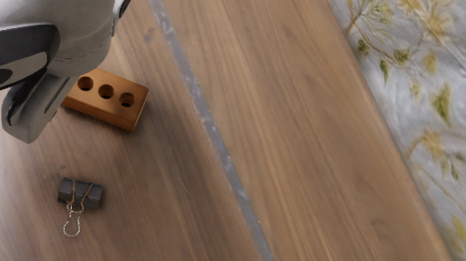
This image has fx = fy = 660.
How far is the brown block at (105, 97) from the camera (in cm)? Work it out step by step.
Physical size ≈ 6.2 cm
Opposite edges: (97, 117), (114, 75)
Size in pixels = √((114 - 97)² + (117 - 75)²) = 45 px
Distance = focal length · physical size / size in pixels = 660 · 6.2 / 45 = 90.9 cm
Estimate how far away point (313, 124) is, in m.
0.953
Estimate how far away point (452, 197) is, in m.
0.910
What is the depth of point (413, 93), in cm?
92.7
